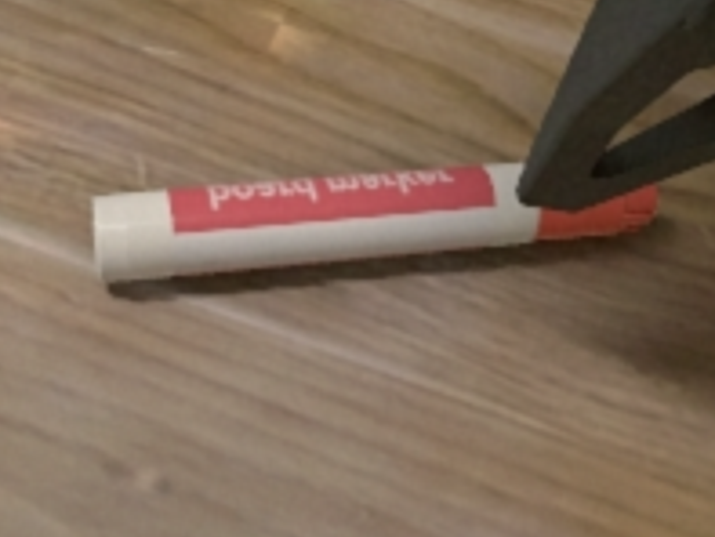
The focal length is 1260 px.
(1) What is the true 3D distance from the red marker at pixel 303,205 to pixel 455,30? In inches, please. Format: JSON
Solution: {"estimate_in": 3.3}
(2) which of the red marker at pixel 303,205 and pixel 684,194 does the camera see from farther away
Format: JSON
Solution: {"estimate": "pixel 684,194"}
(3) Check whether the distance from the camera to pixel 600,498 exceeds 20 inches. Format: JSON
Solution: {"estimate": false}
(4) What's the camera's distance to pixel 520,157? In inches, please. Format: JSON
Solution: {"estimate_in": 11.8}
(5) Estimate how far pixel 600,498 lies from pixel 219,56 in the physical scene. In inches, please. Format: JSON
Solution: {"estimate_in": 5.4}
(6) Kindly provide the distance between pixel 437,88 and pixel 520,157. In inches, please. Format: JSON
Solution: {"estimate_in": 1.1}
